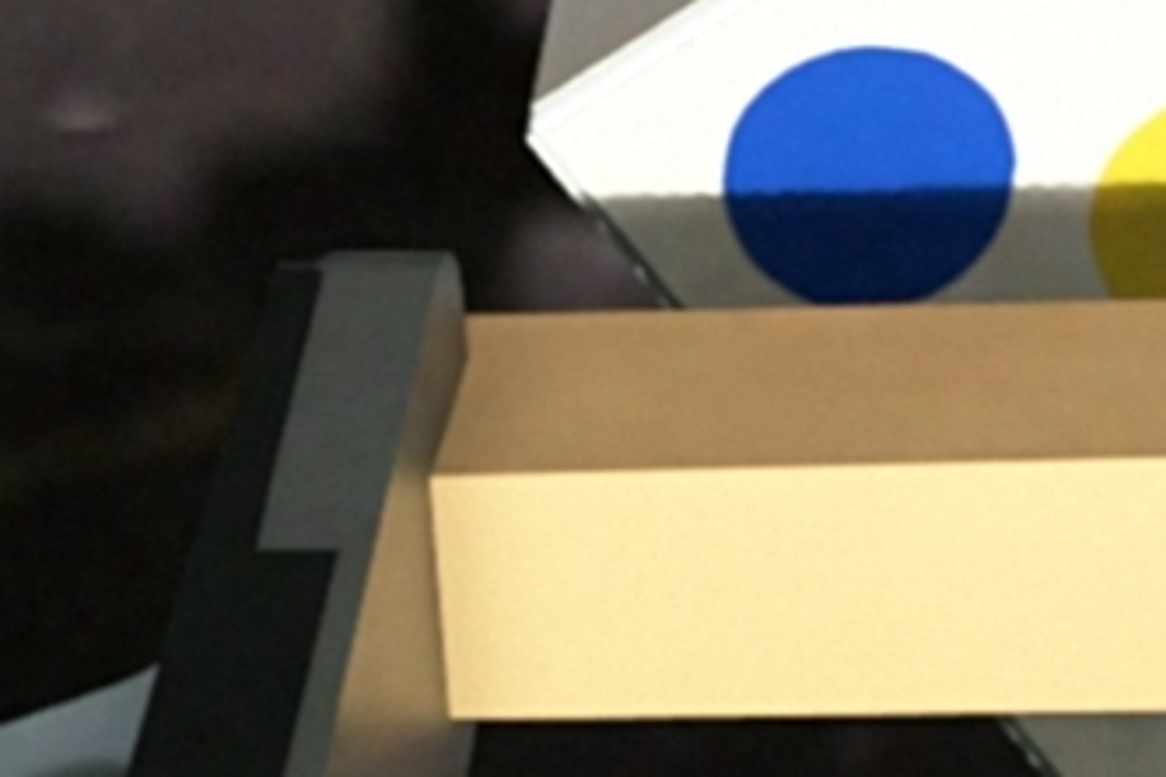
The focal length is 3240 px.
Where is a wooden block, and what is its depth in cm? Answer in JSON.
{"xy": [1055, 540], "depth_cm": 13.5}
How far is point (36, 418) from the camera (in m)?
0.236
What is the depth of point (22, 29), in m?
0.224
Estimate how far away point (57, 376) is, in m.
0.235
